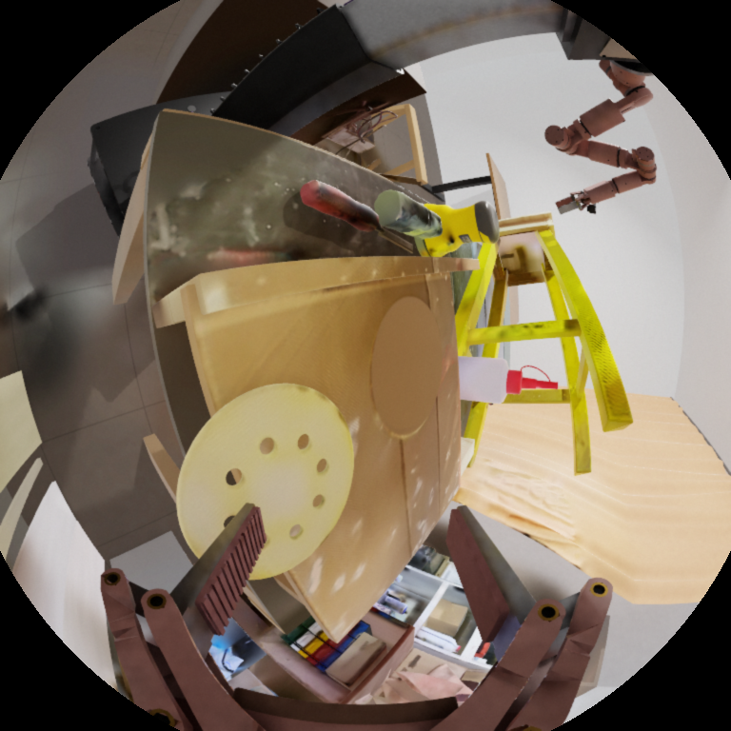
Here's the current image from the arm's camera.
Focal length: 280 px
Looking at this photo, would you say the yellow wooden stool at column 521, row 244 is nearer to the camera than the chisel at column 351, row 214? no
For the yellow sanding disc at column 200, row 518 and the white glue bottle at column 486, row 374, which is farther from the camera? the white glue bottle
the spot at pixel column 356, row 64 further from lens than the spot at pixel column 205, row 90 no
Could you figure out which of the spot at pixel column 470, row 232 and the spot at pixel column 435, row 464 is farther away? the spot at pixel column 470, row 232
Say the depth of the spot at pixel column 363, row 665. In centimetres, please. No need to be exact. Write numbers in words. fifty-four centimetres
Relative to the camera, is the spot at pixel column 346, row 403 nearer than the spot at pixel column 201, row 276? no
